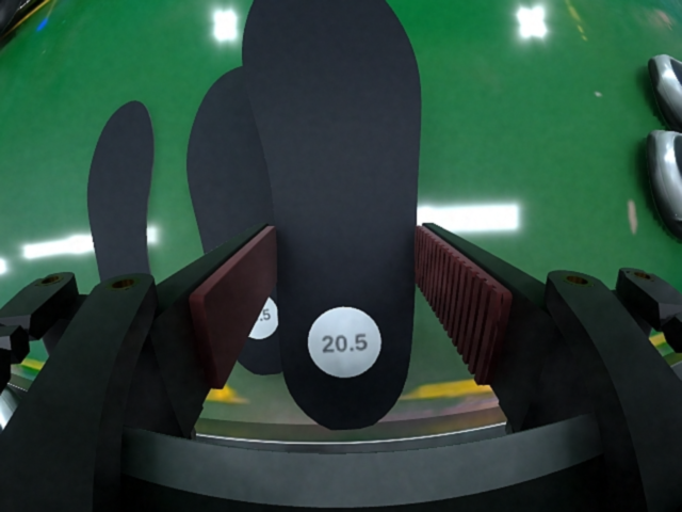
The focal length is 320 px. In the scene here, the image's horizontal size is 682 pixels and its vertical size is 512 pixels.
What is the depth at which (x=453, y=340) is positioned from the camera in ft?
0.250

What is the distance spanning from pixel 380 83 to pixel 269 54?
0.167ft

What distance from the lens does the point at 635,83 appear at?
0.192m

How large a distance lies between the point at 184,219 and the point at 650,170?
0.366 m

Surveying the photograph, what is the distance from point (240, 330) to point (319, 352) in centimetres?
5.5

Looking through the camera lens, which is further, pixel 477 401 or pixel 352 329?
pixel 477 401

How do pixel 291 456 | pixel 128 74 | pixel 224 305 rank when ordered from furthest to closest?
pixel 128 74 > pixel 224 305 > pixel 291 456

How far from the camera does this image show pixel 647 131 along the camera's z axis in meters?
0.190

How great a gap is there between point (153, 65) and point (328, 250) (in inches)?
9.85

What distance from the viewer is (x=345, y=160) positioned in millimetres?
120

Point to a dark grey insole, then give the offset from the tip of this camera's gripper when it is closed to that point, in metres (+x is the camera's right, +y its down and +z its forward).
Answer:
[347,213], offset (0.001, -0.014, -0.003)

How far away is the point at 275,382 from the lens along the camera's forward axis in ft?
0.650

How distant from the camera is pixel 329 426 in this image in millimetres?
123

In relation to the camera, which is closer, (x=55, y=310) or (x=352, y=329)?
(x=55, y=310)

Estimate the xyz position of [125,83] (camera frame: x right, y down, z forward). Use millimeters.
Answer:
(-197, -157, 217)

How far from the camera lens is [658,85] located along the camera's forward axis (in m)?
0.165

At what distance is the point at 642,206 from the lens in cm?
18.8

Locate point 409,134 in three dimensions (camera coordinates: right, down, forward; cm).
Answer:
(2.7, -4.8, 12.0)
